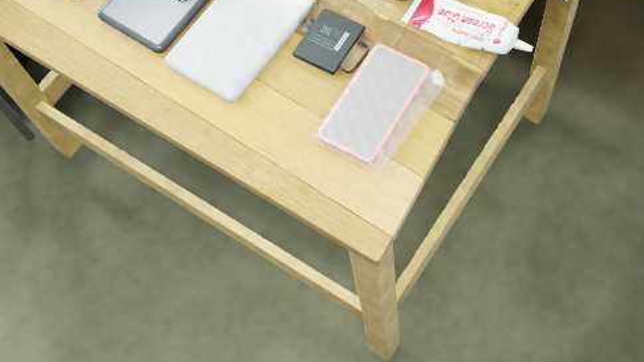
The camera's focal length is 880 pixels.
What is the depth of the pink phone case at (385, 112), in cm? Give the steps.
Actual size ≈ 10.5 cm
Edge pixels: (346, 85), (411, 130)
Apparent size = √((411 - 346)² + (130 - 85)²) = 79 px
Depth = focal length × actual size / apparent size = 880 × 10.5 / 79 = 117.0 cm
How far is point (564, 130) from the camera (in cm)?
193.8
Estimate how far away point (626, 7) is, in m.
2.064
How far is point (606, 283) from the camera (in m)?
1.789
